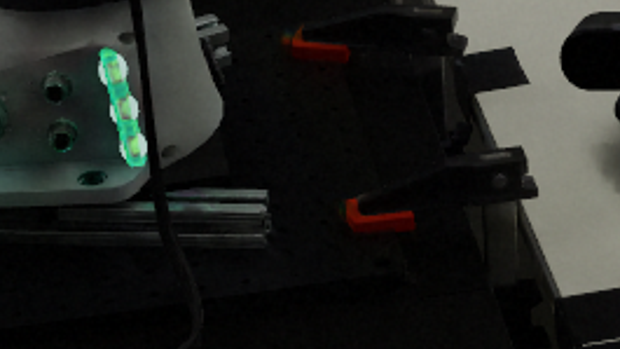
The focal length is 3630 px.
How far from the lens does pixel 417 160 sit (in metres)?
2.13

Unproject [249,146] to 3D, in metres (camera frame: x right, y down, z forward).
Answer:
(-0.036, -0.016, 2.136)

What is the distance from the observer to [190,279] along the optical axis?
198.2 centimetres

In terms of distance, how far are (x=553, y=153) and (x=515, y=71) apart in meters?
0.10

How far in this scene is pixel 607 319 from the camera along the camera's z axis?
2.00 m

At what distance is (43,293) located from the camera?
201.2 centimetres

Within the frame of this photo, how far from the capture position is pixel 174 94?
6.762ft

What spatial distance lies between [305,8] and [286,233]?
0.29m

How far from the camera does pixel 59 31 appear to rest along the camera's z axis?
2018 mm

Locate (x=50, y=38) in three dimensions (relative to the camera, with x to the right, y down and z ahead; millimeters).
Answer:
(-144, -75, 2019)

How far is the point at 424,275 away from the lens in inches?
79.67

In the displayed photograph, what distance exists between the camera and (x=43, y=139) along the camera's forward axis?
204.6 centimetres

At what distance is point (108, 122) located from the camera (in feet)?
6.69

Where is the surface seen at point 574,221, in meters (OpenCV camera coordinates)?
(0.153, 0.027, 2.093)
